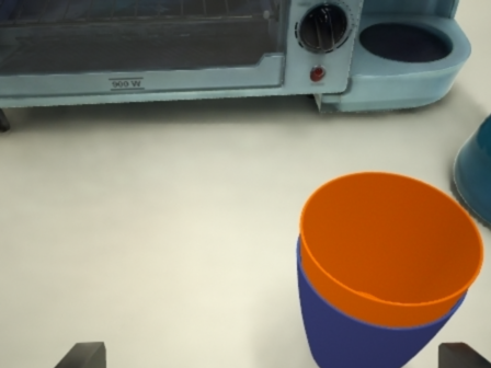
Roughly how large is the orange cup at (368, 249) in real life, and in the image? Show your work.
True size ≈ 7.8 cm
Endpoints: (300, 249), (483, 249)
Apparent size = 483 − 300 = 183 px
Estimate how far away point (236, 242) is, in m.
0.34
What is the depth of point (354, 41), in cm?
39.2
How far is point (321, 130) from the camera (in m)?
0.43
